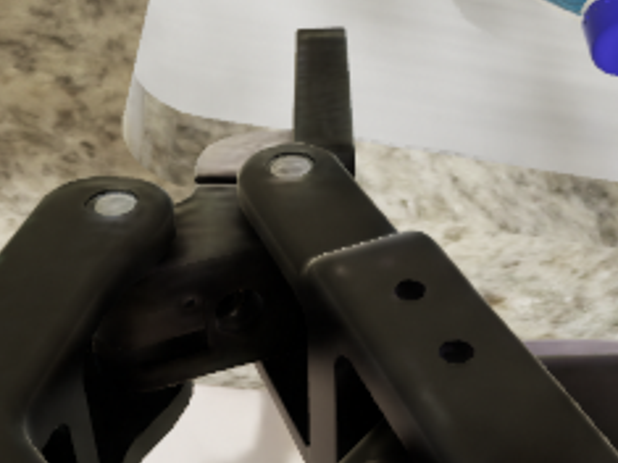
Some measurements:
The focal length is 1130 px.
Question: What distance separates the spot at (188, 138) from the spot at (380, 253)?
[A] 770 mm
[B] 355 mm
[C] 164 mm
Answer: B

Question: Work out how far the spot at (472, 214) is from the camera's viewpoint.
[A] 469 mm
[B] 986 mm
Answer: A

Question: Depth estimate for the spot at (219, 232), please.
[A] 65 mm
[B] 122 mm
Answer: B

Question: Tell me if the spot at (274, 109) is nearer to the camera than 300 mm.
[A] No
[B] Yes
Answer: A

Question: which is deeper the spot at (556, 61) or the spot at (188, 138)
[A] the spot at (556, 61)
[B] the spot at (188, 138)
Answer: A

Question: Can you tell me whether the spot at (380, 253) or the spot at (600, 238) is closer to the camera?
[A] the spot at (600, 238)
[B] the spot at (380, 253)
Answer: B

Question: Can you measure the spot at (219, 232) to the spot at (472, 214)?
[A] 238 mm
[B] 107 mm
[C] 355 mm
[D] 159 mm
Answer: C

